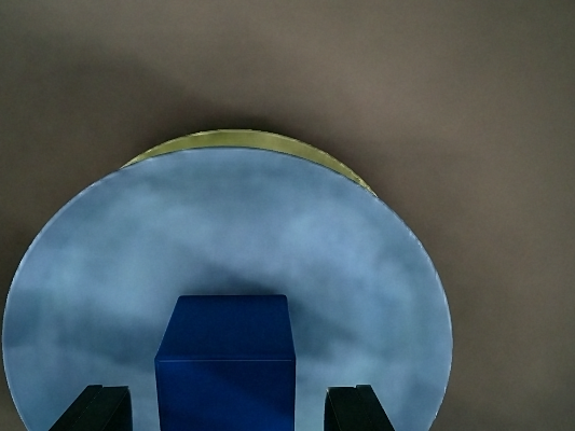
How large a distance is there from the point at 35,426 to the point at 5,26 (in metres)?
0.189

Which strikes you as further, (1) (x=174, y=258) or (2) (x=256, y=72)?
(2) (x=256, y=72)

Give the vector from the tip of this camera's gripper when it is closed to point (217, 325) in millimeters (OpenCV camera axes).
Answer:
(-6, -28, 0)

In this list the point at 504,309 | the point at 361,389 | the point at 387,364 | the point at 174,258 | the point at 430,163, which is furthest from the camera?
the point at 504,309

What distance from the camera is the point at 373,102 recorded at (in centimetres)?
22.6

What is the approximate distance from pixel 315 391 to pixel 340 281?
0.060m

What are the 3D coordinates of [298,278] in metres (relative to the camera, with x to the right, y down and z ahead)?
(0.005, 0.028, 0.191)

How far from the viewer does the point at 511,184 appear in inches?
9.61

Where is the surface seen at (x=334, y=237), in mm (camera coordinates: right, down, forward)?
(21, 10, 186)

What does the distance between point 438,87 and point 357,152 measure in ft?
0.172

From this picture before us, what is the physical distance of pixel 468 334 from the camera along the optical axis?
0.270 meters

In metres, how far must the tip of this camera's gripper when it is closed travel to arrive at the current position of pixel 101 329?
0.072

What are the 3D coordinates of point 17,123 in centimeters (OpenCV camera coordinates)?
(-14.1, -4.8, 21.6)

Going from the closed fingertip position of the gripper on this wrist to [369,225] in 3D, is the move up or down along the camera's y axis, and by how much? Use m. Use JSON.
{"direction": "up", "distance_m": 0.066}

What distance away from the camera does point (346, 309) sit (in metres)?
0.197

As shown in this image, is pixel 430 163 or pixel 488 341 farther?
pixel 488 341

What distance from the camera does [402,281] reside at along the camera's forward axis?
18.8 centimetres

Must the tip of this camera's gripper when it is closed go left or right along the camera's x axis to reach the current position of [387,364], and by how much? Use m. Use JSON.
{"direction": "right", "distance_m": 0.069}

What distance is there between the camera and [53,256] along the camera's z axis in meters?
0.168

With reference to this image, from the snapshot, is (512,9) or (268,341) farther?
(512,9)

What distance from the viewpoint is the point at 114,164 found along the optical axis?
0.225 metres

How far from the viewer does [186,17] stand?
0.208 metres

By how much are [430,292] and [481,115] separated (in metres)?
0.110

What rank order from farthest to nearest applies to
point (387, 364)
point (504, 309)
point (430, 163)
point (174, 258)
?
point (504, 309) → point (430, 163) → point (387, 364) → point (174, 258)

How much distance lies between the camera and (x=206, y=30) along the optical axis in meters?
0.210

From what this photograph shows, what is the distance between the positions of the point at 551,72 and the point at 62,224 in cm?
24.7

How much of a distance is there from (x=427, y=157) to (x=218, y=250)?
12.8 centimetres
